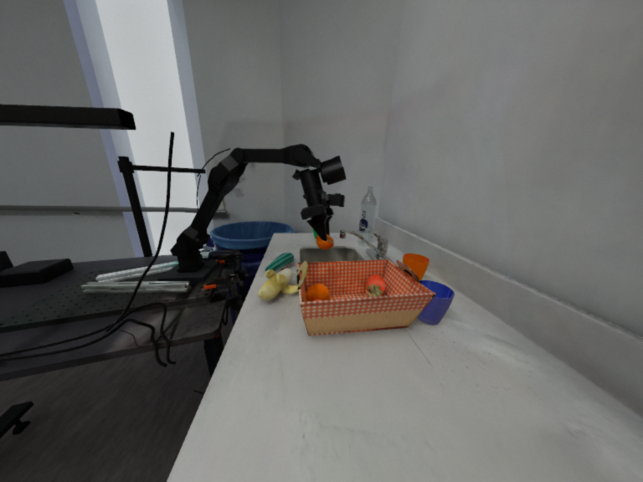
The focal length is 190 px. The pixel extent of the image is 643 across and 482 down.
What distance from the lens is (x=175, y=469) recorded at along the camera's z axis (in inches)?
8.24

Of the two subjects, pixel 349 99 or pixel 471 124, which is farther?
pixel 349 99

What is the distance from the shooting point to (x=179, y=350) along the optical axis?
1.360 metres

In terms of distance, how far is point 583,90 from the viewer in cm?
33.9

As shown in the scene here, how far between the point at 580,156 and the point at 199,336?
2.801 ft

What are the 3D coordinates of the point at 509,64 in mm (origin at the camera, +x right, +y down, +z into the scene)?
(449, -423, 456)

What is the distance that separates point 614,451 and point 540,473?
0.376ft

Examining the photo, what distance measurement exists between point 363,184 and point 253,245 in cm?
77.8

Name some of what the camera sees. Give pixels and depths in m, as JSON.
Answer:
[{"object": "hanging cord", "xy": [152, 329], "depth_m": 0.431}, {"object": "red checkered basket", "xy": [348, 314], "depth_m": 0.373}, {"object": "plush watermelon", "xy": [276, 265], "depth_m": 0.660}]

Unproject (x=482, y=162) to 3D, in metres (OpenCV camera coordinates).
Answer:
(0.442, -0.215, 0.524)

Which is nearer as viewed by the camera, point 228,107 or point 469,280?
point 469,280

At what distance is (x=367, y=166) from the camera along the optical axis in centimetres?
117.4

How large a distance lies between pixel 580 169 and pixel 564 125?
0.308 feet

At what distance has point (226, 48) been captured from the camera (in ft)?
4.382

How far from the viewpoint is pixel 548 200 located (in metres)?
0.388

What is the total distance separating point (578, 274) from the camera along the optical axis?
1.139 ft

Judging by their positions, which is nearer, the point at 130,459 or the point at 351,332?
the point at 351,332

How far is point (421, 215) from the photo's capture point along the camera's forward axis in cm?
78.3
